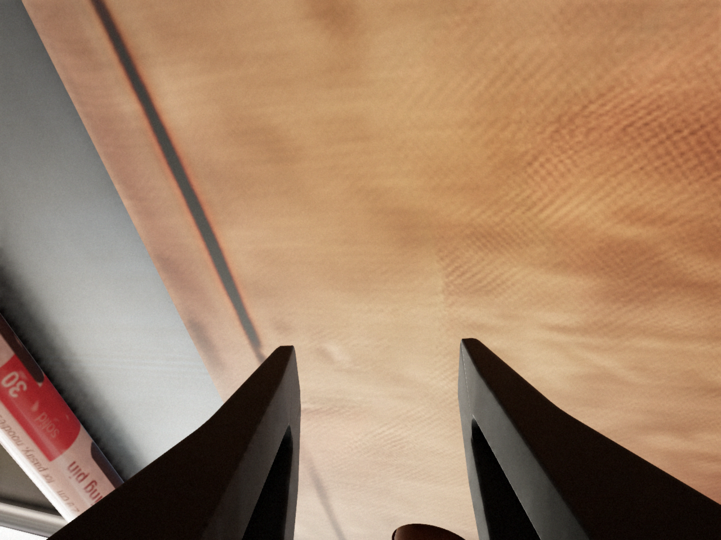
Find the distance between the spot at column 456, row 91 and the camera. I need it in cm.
roughly 12.1 cm
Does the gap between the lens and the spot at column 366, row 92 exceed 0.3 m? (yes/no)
no
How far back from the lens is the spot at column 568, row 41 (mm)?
roughly 110 mm
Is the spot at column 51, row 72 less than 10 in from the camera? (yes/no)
yes
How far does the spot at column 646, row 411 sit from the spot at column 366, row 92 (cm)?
roughly 10.3 cm
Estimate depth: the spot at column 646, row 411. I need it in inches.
roughly 6.1 in
